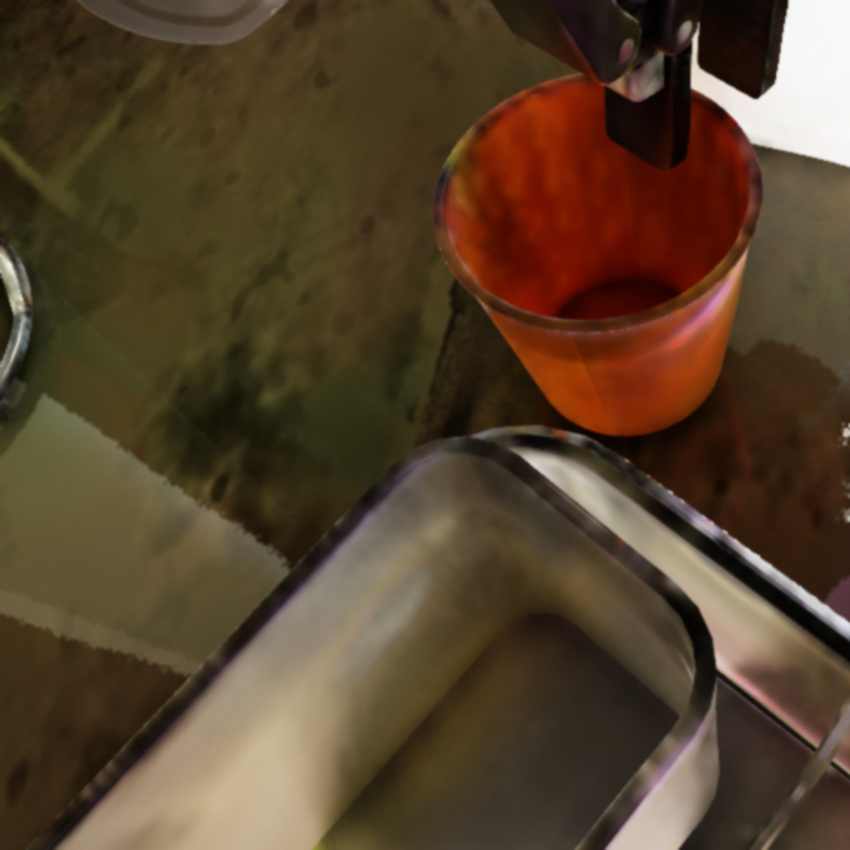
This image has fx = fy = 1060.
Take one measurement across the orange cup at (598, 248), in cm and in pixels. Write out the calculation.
True size ≈ 7.9 cm
Edge pixels: (434, 206), (740, 285)
Size in the image = √((740 - 434)² + (285 - 206)²) = 316 px
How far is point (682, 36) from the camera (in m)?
0.23
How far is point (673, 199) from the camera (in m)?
0.31
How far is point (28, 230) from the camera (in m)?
0.40
